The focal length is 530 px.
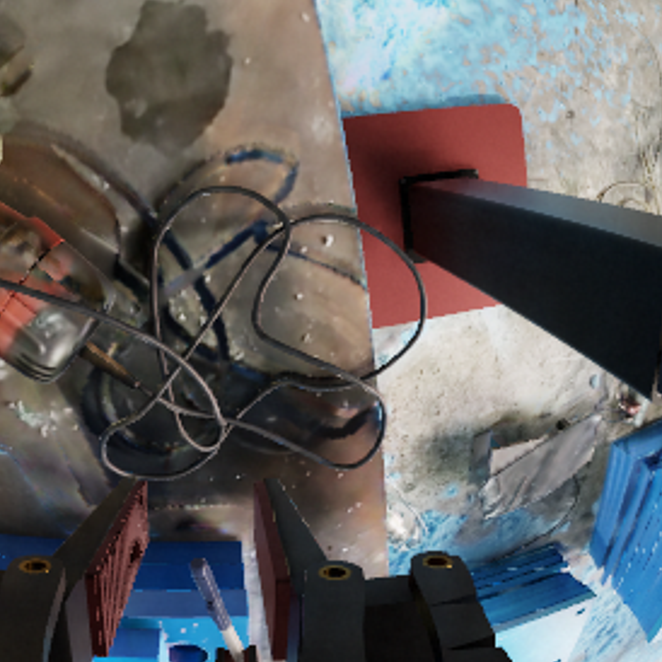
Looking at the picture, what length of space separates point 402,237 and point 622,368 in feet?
2.257

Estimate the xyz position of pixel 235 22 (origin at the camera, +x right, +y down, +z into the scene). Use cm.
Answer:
(-5.8, -21.3, 31.9)

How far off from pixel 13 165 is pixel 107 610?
0.339 meters

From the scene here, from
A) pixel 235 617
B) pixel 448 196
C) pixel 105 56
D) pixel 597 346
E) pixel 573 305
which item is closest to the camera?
pixel 105 56

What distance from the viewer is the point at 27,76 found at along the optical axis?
297 mm

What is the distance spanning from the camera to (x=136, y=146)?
33.4 centimetres

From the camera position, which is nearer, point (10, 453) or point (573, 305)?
point (10, 453)

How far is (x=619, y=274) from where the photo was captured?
1.646 feet

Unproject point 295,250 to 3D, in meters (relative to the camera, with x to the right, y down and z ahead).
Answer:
(-0.025, -0.059, 0.384)

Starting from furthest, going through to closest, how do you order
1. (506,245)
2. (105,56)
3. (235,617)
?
(506,245) > (235,617) > (105,56)

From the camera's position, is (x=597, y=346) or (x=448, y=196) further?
(x=448, y=196)

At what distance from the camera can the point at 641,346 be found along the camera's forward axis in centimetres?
48.4

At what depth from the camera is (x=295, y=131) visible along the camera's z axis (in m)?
0.355

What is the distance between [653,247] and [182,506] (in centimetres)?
50.7

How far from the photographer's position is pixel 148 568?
1.367 ft

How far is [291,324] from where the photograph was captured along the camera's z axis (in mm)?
404

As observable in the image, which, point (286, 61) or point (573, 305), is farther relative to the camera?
point (573, 305)

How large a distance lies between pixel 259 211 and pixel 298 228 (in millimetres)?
31

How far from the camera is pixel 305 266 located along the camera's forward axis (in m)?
0.390

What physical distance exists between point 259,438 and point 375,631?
14.07 inches

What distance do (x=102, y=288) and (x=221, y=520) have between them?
251mm

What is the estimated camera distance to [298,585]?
91mm

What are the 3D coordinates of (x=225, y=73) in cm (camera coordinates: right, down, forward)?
(-6.7, -17.8, 33.0)
